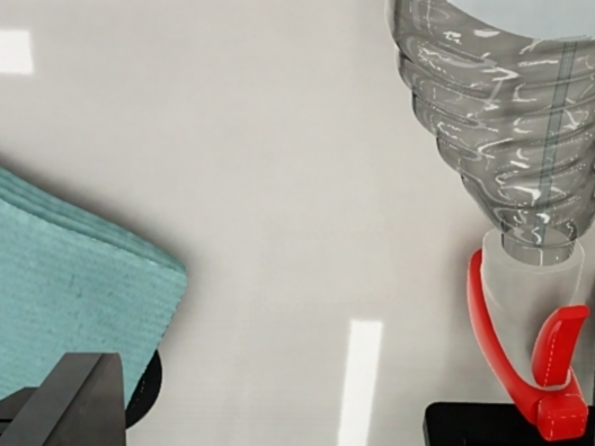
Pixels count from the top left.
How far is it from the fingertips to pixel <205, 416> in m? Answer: Approx. 0.312 m
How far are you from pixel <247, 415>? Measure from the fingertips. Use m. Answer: Approx. 0.310 m
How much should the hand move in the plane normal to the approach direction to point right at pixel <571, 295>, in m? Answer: Right by 0.088 m and down by 0.040 m
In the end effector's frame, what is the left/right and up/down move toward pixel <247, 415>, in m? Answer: Left by 0.036 m and down by 0.123 m
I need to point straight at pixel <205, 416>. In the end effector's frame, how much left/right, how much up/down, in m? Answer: Left by 0.055 m and down by 0.123 m
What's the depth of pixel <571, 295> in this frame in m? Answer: Approx. 0.331 m
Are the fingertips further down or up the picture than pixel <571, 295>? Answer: Down
